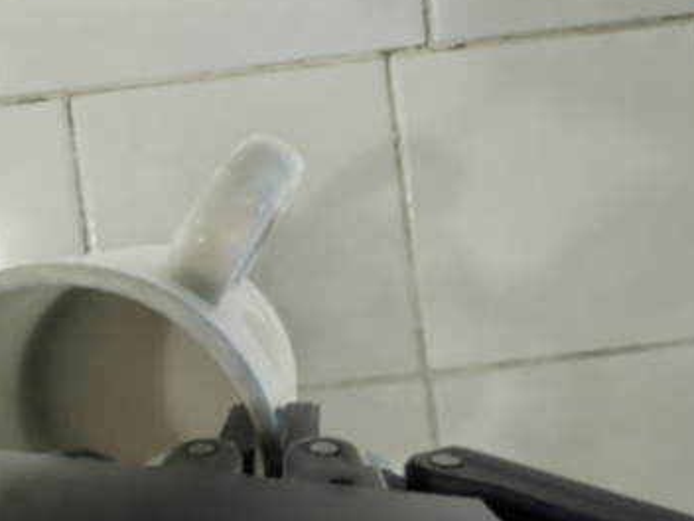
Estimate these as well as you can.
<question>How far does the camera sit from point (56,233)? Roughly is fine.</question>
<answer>About 0.29 m</answer>
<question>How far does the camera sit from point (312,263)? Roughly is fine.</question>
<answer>About 0.29 m</answer>
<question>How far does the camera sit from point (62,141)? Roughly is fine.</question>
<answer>About 0.29 m</answer>
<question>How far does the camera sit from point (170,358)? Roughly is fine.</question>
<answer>About 0.24 m</answer>
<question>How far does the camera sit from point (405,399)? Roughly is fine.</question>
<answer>About 0.30 m</answer>
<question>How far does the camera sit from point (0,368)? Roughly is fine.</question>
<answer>About 0.22 m</answer>
